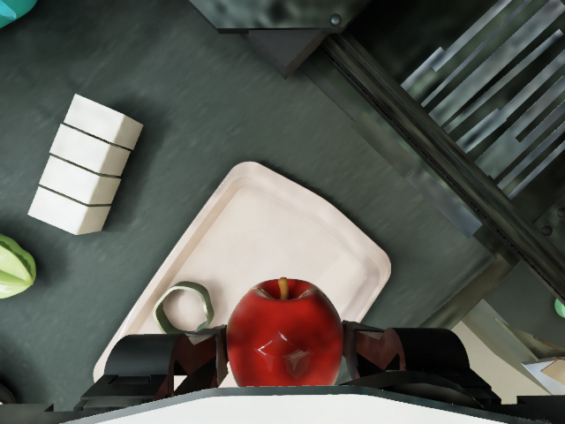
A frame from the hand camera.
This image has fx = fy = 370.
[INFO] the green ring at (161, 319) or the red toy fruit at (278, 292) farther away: the green ring
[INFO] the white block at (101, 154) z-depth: 259mm
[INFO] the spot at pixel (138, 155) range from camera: 296mm
